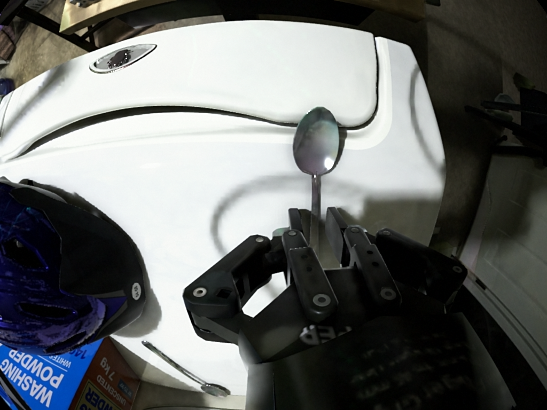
what's the real distance the metal spoon @ column 315, row 158 to point column 53, row 276
=> 9.3 inches
In this picture, how far from the camera is the metal spoon @ column 315, row 158?
=> 6.7 inches
Camera-to-white appliance @ column 288, row 85 range?
=> 6.7 inches
I'm trying to tell which is farther from the camera, point column 482, row 123 or point column 77, row 171.
=> point column 482, row 123
